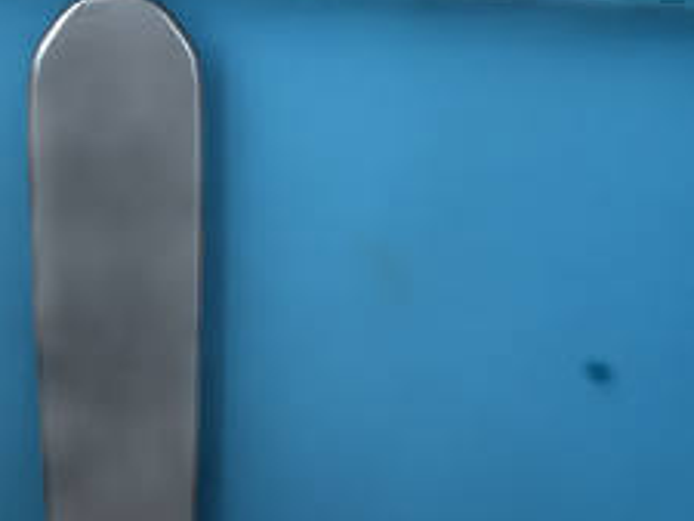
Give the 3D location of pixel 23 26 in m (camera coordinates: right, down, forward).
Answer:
(-0.020, -0.014, 0.090)

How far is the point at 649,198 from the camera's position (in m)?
0.10

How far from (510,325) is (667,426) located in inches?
0.55

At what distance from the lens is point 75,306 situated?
0.308 ft

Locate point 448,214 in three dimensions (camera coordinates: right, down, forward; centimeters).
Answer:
(0.6, -0.3, 9.8)

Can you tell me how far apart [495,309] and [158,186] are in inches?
0.96

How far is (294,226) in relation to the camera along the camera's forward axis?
9.7cm

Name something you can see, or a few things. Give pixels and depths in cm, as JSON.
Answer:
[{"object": "silver metal scalpel", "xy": [140, 500], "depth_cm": 9.9}]

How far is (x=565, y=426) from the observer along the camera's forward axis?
0.10m

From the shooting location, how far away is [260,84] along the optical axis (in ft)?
0.31

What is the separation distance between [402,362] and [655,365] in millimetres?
17

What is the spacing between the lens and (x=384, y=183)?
97 millimetres

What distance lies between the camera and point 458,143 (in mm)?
97

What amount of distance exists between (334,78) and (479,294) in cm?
1.8

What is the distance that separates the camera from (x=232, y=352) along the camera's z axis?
0.326ft
